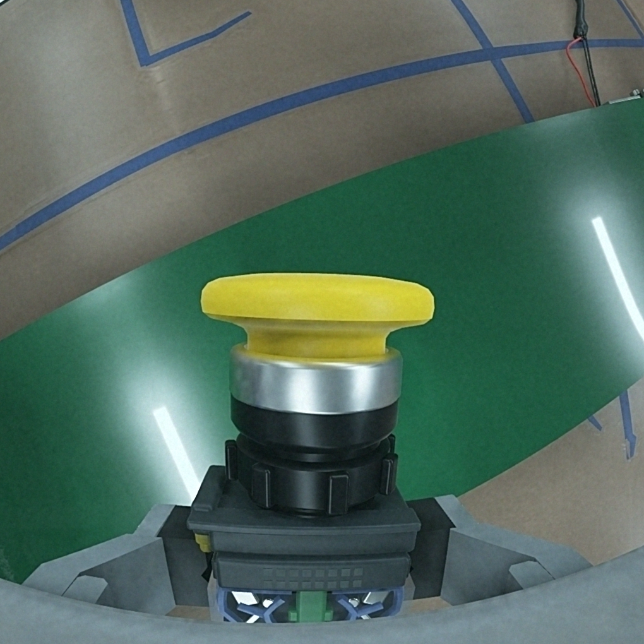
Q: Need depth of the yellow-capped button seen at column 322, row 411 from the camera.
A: Approx. 2.2 inches.
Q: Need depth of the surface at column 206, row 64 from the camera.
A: Approx. 9.0 inches.
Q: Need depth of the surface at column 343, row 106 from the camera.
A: Approx. 9.3 inches.
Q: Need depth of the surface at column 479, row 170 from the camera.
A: Approx. 6.7 inches.
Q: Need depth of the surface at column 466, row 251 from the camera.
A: Approx. 6.8 inches.
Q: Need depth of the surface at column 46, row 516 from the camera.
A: Approx. 6.2 inches.
